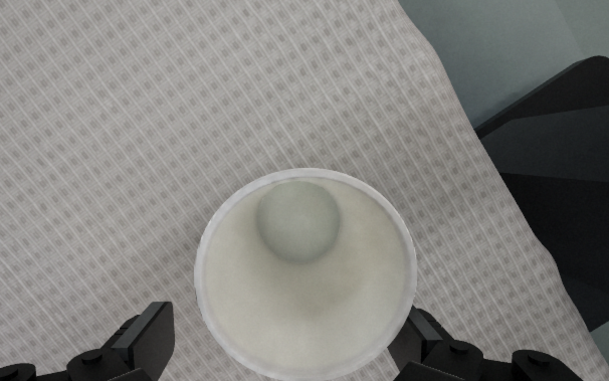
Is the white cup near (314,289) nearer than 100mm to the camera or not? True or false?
false
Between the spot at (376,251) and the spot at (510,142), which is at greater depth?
the spot at (510,142)
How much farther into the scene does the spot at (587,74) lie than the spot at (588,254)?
~435mm
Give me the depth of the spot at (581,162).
~334mm
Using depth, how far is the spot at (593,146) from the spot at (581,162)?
~31mm
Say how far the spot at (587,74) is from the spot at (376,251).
~901mm
